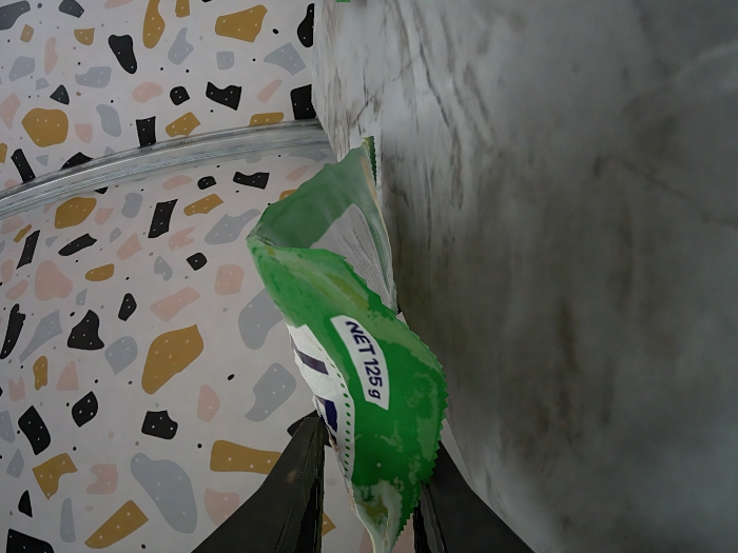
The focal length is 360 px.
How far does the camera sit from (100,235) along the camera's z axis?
306 millimetres

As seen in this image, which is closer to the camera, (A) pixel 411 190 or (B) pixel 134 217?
(A) pixel 411 190

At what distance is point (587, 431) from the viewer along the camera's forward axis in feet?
0.230

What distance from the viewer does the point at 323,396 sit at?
77 mm

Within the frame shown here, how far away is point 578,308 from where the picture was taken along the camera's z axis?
2.81 inches

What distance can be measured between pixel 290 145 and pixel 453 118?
329 mm

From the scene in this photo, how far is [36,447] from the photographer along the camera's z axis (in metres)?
0.176

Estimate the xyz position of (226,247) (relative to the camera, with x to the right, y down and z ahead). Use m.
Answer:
(-0.129, -0.027, 0.309)

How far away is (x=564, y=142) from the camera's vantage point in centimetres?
6.6

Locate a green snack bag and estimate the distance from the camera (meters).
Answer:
[346,288], 0.044 meters

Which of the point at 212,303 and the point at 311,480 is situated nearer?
the point at 311,480

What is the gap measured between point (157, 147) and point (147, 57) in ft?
0.364

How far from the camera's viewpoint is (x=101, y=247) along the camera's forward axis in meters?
0.298

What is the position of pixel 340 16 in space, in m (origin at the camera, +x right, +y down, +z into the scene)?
(-0.021, -0.178, 0.204)

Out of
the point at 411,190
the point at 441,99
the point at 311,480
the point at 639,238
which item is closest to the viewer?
the point at 639,238

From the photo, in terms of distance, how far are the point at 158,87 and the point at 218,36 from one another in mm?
86

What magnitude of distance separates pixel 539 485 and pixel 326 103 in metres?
0.302

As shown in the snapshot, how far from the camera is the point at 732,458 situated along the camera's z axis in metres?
0.033
